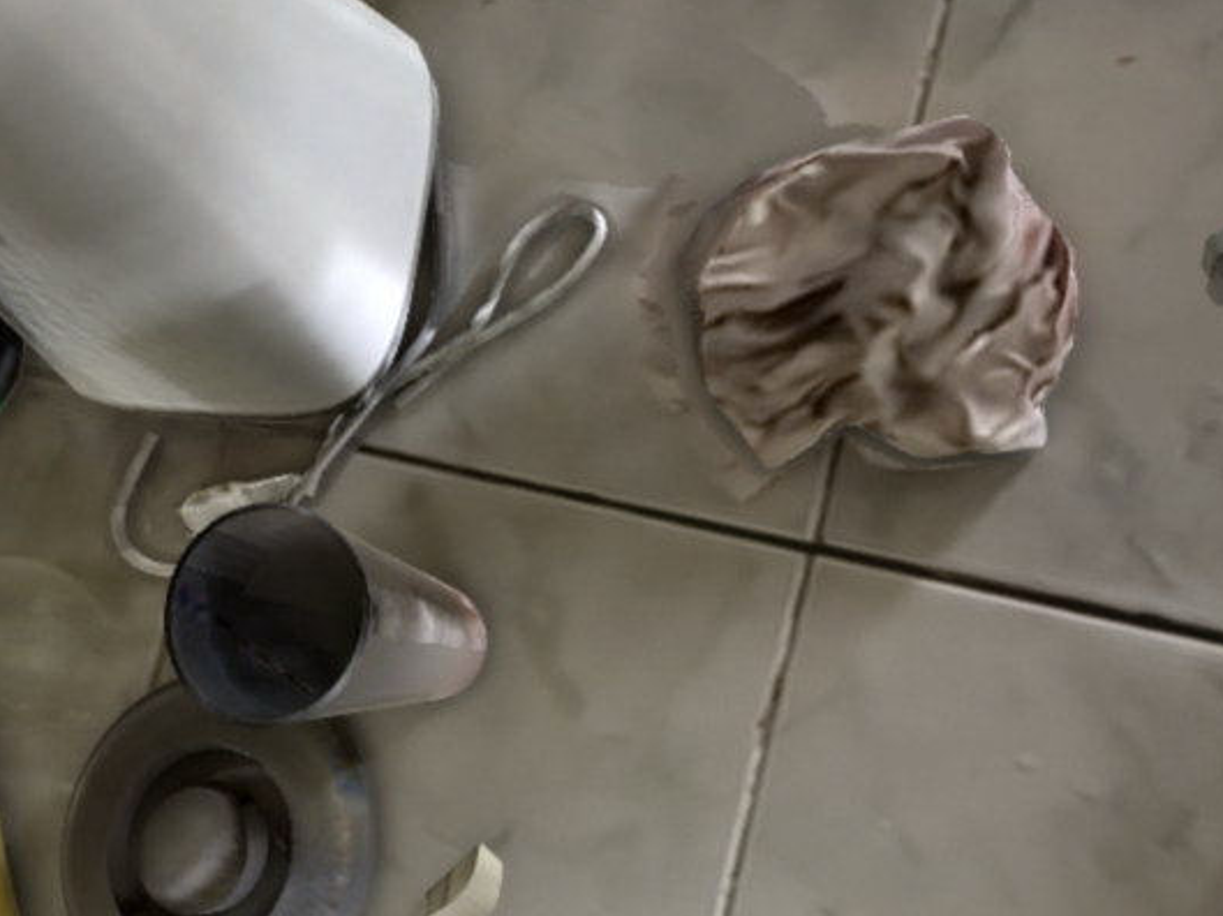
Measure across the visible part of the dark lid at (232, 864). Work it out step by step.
True size ≈ 12.9 cm
Edge pixels: (64, 825), (365, 896)
Size in pixels = √((365 - 64)² + (896 - 825)²) = 309 px
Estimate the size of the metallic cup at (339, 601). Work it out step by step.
True size ≈ 8.8 cm
Edge pixels: (164, 632), (443, 584)
Size in pixels = √((443 - 164)² + (632 - 584)²) = 283 px
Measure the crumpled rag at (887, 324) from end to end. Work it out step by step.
True size ≈ 11.2 cm
Edge pixels: (846, 143), (917, 455)
Size in pixels = √((917 - 846)² + (455 - 143)²) = 320 px
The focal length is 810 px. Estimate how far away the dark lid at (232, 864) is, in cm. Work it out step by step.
Depth = focal length · true size / size in pixels = 810 · 12.9 / 309 = 33.8 cm
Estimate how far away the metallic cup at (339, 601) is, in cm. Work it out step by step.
Depth = focal length · true size / size in pixels = 810 · 8.8 / 283 = 25.2 cm
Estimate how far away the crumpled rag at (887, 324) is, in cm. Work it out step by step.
Depth = focal length · true size / size in pixels = 810 · 11.2 / 320 = 28.4 cm
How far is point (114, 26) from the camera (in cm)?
21.0
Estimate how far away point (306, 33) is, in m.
0.269
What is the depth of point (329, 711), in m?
0.232
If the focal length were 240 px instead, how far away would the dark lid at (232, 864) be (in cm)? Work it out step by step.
Depth = focal length · true size / size in pixels = 240 · 12.9 / 309 = 10.0 cm
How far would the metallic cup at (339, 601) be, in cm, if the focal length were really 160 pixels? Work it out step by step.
Depth = focal length · true size / size in pixels = 160 · 8.8 / 283 = 5.0 cm
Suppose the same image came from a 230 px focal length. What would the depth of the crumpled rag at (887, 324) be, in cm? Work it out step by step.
Depth = focal length · true size / size in pixels = 230 · 11.2 / 320 = 8.1 cm
